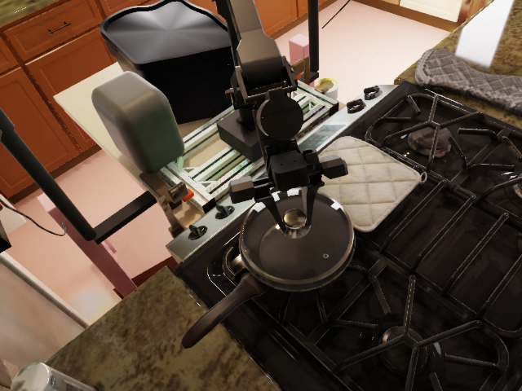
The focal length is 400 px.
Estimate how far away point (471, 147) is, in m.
0.92
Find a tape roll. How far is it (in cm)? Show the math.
Location: (330, 87)
Edge pixels: (317, 81), (338, 91)
Apparent span = √((338 - 317)² + (91 - 81)²) = 23 px
True span ≈ 7.4 cm
Distance from the camera = focal length × true span / apparent span = 400 × 7.4 / 23 = 128.7 cm
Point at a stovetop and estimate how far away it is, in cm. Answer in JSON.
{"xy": [469, 200], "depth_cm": 74.2}
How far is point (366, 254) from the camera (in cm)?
78.0
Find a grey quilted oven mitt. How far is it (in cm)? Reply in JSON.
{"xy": [444, 78], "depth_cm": 103.1}
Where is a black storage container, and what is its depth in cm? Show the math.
Location: (164, 28)
Edge pixels: (109, 43), (224, 22)
Apparent span = √((224 - 109)² + (43 - 22)²) = 117 px
True span ≈ 32.6 cm
Distance from the camera = focal length × true span / apparent span = 400 × 32.6 / 117 = 111.5 cm
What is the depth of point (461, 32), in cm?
119.3
